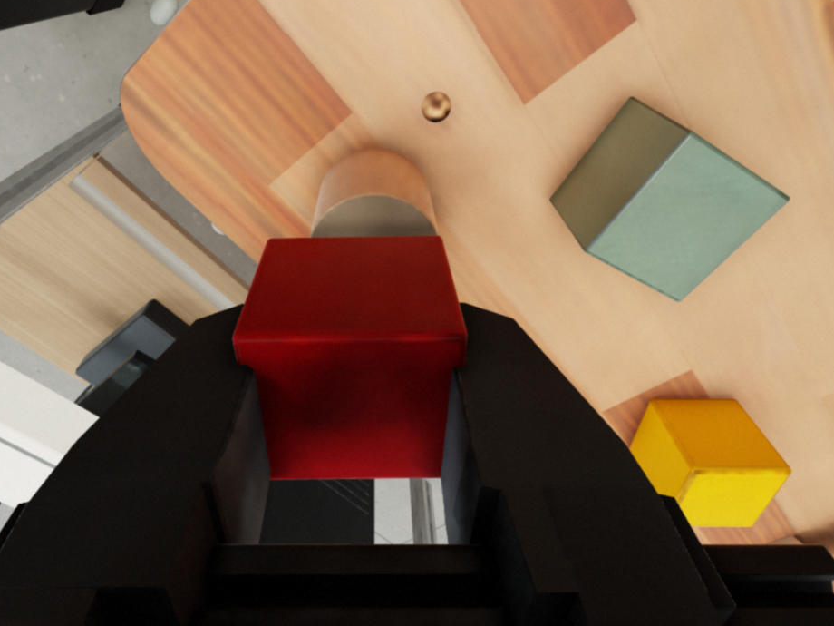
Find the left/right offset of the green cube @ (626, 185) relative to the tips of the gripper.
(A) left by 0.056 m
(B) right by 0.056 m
(B)

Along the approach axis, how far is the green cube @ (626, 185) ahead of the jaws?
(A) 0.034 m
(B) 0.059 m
(A)

